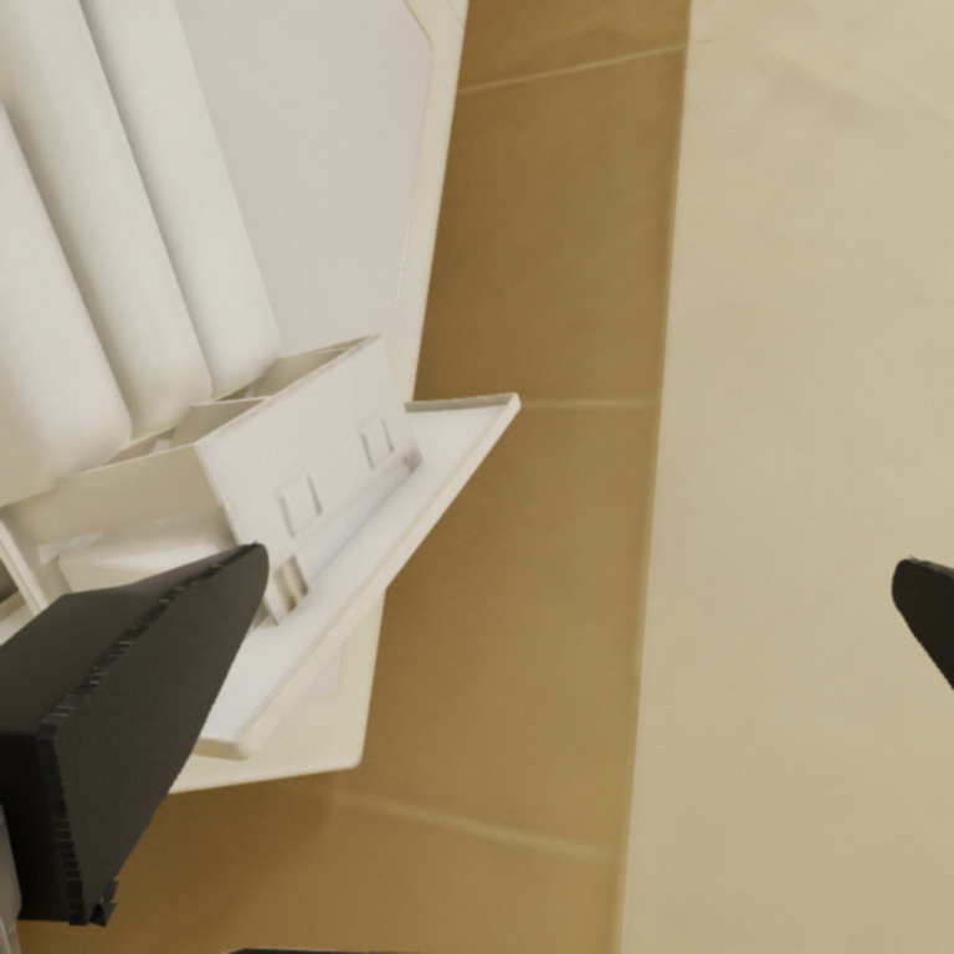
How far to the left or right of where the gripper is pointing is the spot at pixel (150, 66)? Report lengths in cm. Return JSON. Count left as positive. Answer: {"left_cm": 11.8}
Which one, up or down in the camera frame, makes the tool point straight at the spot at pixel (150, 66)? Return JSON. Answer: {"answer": "up"}
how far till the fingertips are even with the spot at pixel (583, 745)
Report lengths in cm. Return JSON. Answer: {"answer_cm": 32.0}
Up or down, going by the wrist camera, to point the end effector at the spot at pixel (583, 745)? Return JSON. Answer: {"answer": "down"}
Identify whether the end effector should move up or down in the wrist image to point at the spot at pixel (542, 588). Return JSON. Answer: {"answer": "down"}
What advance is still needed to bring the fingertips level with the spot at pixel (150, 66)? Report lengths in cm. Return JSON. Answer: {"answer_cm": 13.1}
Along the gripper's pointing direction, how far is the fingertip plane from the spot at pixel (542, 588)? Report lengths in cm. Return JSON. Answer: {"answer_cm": 38.6}
